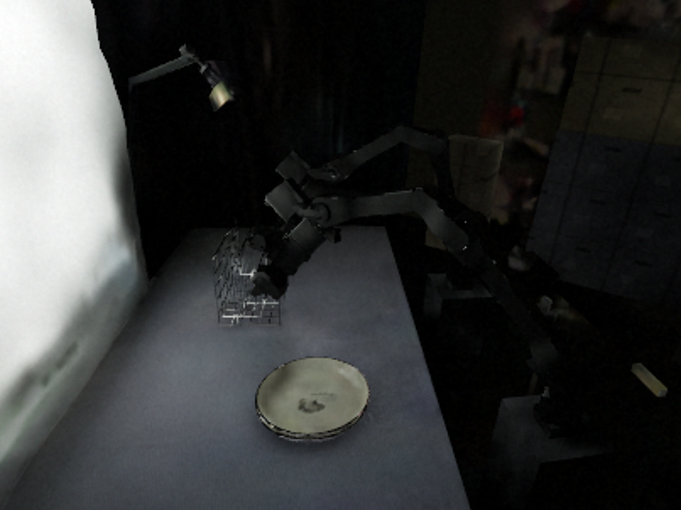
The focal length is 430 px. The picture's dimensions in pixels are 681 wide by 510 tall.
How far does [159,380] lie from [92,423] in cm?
11.1

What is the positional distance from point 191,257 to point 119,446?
64.4 centimetres

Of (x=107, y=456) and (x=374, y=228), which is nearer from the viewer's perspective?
(x=107, y=456)

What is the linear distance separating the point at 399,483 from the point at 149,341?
1.833ft

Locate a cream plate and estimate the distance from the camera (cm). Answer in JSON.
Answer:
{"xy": [286, 396], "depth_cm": 71.5}

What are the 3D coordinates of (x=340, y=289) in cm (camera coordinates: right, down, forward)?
(0.6, 8.9, 108.3)

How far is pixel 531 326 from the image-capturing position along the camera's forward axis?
61.7 cm

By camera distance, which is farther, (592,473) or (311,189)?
(311,189)

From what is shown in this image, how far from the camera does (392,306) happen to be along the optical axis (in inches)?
39.79

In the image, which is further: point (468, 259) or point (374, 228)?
point (374, 228)

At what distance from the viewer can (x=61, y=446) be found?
25.76 inches

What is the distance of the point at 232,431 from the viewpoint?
26.39 inches

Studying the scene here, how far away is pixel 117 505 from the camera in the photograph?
56.6cm

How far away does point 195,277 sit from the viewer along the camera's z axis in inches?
44.30

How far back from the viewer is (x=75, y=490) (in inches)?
23.19

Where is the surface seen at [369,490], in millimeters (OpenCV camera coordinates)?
(41, 322, 568)

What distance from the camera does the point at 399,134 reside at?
3.166 ft

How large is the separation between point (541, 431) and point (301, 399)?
1.321 ft
